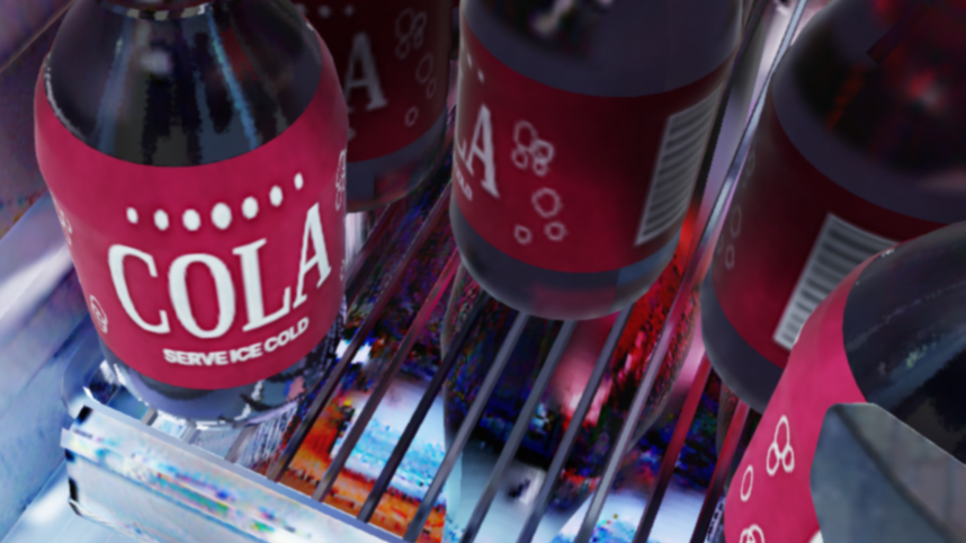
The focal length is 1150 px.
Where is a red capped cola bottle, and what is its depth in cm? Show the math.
Pixel: (242, 211)
Endpoints: (35, 139), (347, 139)
Apparent size = 347 - 35 = 312 px
Actual size ≈ 4.9 cm
Depth = focal length * actual size / apparent size = 1150 * 4.9 / 312 = 18.1 cm
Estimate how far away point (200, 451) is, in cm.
22.0
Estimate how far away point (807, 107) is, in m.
0.18
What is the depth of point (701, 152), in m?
0.22
